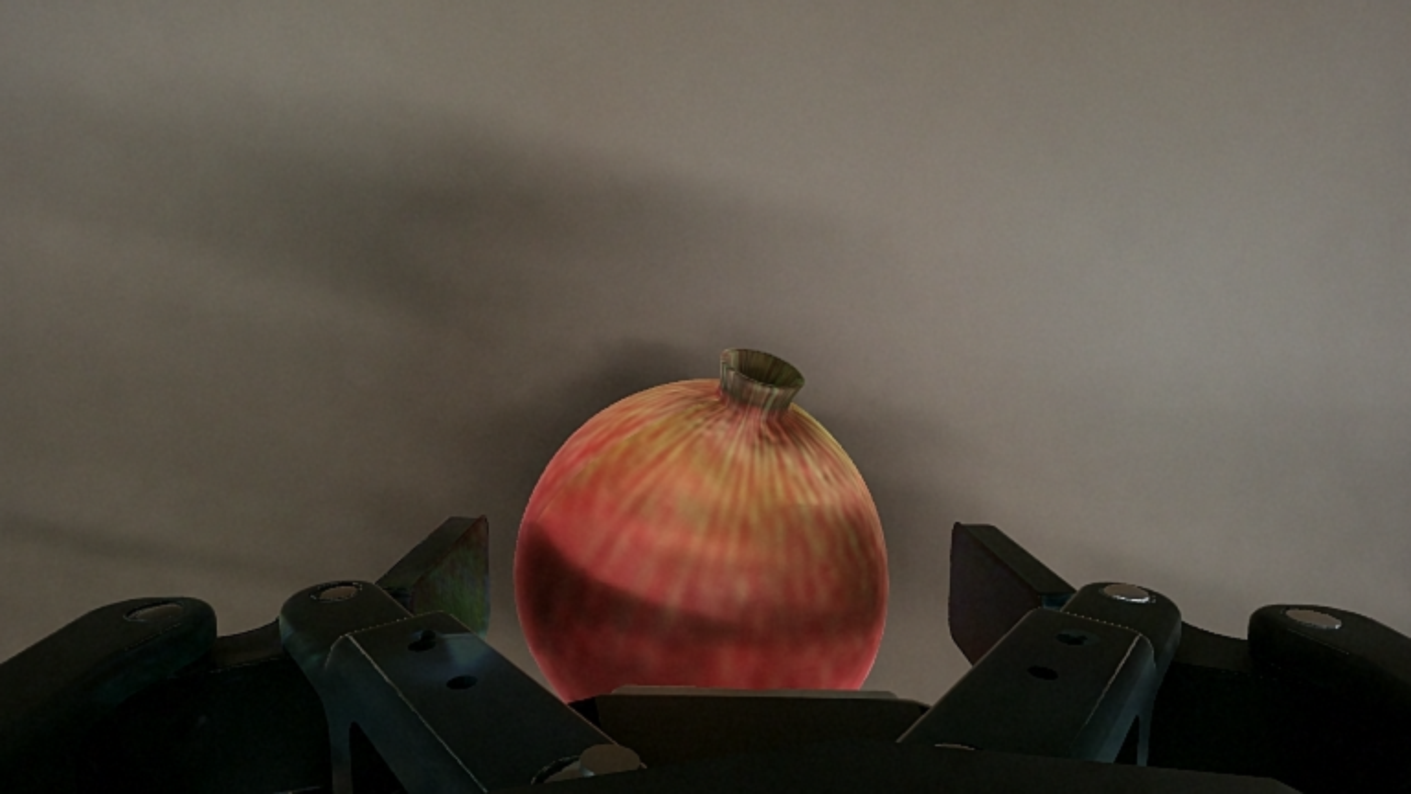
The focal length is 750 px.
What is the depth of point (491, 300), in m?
0.189
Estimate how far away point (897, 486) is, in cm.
19.6
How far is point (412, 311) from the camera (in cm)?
18.9
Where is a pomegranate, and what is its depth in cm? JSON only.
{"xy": [779, 515], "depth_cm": 12.9}
